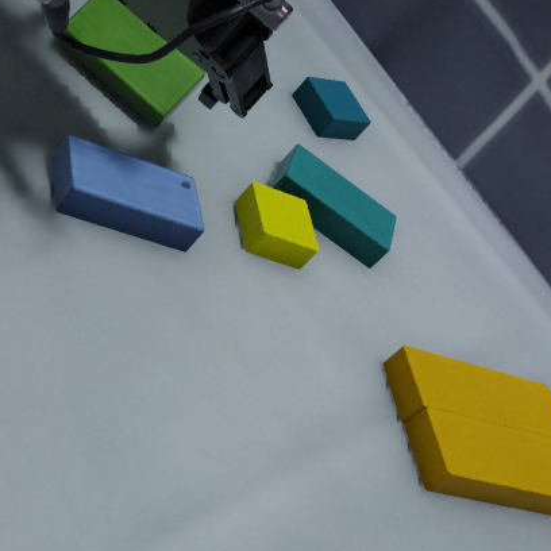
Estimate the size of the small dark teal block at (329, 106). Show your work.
Actual span ~ 4.0 cm
Edge pixels: (310, 77), (351, 140)
Span in the image = sqrt((351 - 310)**2 + (140 - 77)**2) = 75 px
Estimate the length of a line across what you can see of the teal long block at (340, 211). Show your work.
Actual span ~ 6.3 cm
Edge pixels: (279, 166), (390, 248)
Span in the image = sqrt((390 - 279)**2 + (248 - 166)**2) = 138 px
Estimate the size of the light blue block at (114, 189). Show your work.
Actual span ~ 6.3 cm
Edge pixels: (52, 169), (202, 219)
Span in the image = sqrt((202 - 52)**2 + (219 - 169)**2) = 158 px
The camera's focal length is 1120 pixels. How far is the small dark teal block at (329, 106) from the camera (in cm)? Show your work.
Distance = focal length * actual span / span in the image = 1120 * 4.0 / 75 = 59.7 cm
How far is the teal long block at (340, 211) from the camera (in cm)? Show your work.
Distance = focal length * actual span / span in the image = 1120 * 6.3 / 138 = 51.1 cm
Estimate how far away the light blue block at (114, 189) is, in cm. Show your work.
Distance = focal length * actual span / span in the image = 1120 * 6.3 / 158 = 44.7 cm
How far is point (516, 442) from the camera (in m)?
0.47
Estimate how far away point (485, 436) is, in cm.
46.0
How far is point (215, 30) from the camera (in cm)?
40.5
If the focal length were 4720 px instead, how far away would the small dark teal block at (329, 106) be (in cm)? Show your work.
Distance = focal length * actual span / span in the image = 4720 * 4.0 / 75 = 251.7 cm
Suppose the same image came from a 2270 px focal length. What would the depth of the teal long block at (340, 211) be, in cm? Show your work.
Distance = focal length * actual span / span in the image = 2270 * 6.3 / 138 = 103.6 cm
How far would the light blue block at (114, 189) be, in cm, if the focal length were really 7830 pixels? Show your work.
Distance = focal length * actual span / span in the image = 7830 * 6.3 / 158 = 312.2 cm
